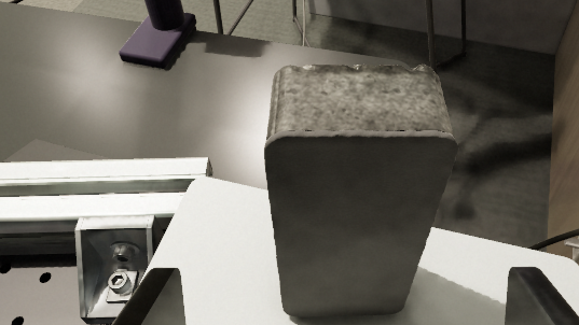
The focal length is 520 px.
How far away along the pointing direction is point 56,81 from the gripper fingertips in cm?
28.6 centimetres.
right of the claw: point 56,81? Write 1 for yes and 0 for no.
0
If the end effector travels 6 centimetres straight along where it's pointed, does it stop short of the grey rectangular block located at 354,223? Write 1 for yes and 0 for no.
0
